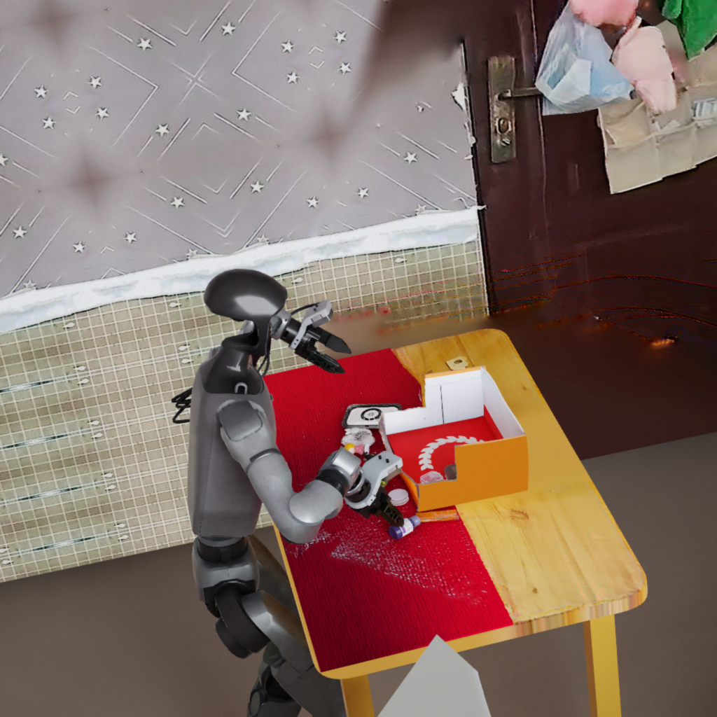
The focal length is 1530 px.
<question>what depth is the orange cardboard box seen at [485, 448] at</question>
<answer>Approximately 2.79 m</answer>
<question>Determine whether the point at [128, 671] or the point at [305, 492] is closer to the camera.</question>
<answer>The point at [305, 492]</answer>
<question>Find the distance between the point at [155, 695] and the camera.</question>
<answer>Approximately 3.61 m</answer>
